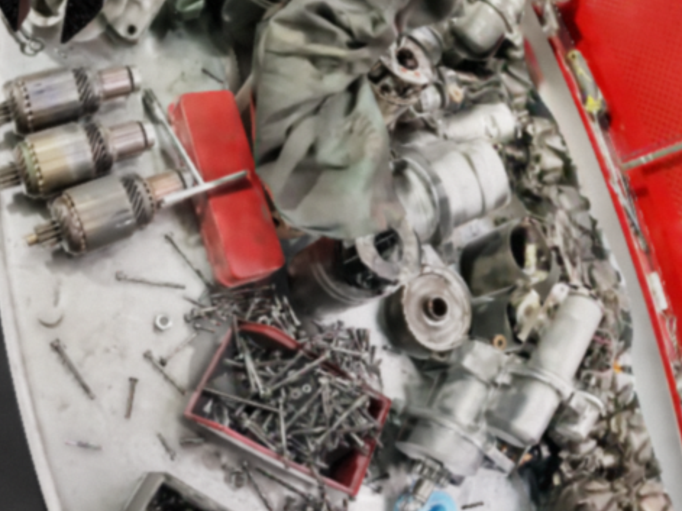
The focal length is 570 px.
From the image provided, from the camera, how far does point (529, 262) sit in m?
0.69

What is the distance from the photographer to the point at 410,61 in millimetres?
597

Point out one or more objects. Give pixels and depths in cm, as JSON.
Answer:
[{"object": "grey starter housing", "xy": [475, 371], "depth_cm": 54.2}, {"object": "grey green cloth rag", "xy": [296, 51], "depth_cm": 44.8}]

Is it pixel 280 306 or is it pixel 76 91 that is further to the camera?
pixel 280 306

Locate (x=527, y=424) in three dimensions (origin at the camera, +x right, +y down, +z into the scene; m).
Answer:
(0.171, 0.157, 0.490)

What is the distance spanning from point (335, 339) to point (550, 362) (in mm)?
217

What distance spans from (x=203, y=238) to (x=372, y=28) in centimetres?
25.3

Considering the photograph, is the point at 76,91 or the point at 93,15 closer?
the point at 93,15

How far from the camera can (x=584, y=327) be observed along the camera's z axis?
0.52 m

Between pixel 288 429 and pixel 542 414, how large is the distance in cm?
23.4

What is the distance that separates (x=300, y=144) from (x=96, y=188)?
0.18m

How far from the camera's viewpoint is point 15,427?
918 millimetres

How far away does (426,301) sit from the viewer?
61.4 cm

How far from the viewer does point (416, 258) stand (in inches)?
19.57

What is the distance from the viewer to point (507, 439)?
52.0cm

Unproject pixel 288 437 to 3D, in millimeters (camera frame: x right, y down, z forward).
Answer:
(-45, 155, 465)

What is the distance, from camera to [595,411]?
0.52 meters

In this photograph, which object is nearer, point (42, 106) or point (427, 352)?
point (42, 106)
